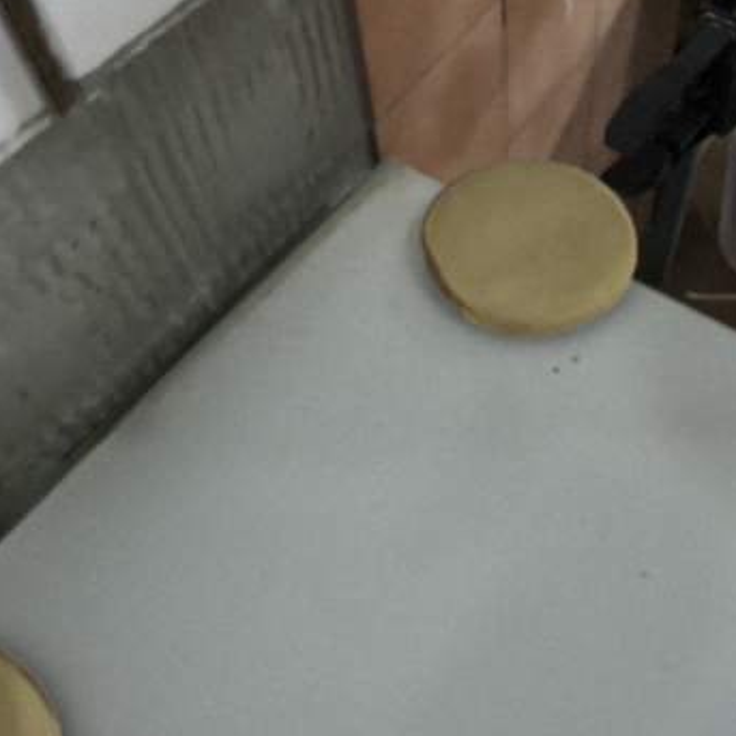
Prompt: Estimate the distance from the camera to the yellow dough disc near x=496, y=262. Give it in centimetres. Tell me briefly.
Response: Roughly 61.7 centimeters from the viewpoint.

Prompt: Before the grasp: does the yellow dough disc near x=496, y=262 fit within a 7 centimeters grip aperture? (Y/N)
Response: N

